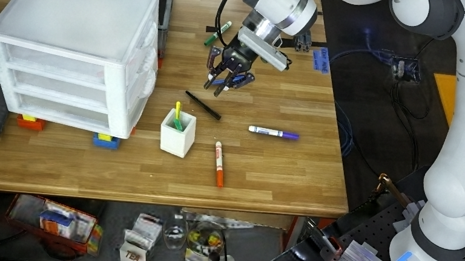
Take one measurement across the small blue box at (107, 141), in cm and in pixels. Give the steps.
Real size ≈ 6.6 cm
Endpoints: (93, 138), (119, 144)
Size in pixels = √((119 - 93)² + (144 - 138)²) = 27 px
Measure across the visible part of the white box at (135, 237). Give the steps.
Real size ≈ 10.5 cm
Endpoints: (124, 234), (154, 244)
Size in pixels = √((154 - 124)² + (244 - 234)²) = 32 px
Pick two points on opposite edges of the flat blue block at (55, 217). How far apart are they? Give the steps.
Real size ≈ 10.6 cm
Endpoints: (41, 213), (70, 222)
Size in pixels = √((70 - 41)² + (222 - 213)²) = 30 px
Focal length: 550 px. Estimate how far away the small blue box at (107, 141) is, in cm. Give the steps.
Distance from the camera = focal length × real size / size in pixels = 550 × 6.6 / 27 = 134.4 cm
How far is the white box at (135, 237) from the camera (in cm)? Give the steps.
Distance from the camera = focal length × real size / size in pixels = 550 × 10.5 / 32 = 180.5 cm
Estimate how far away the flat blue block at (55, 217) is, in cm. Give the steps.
Distance from the camera = focal length × real size / size in pixels = 550 × 10.6 / 30 = 194.3 cm
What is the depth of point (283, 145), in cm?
148.1
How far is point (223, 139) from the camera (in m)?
1.47
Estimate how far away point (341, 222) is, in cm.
133.7
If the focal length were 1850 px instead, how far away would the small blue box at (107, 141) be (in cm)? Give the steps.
Distance from the camera = focal length × real size / size in pixels = 1850 × 6.6 / 27 = 452.2 cm
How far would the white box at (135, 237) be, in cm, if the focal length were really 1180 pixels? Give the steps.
Distance from the camera = focal length × real size / size in pixels = 1180 × 10.5 / 32 = 387.2 cm
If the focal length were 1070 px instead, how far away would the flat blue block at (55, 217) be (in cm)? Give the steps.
Distance from the camera = focal length × real size / size in pixels = 1070 × 10.6 / 30 = 378.1 cm
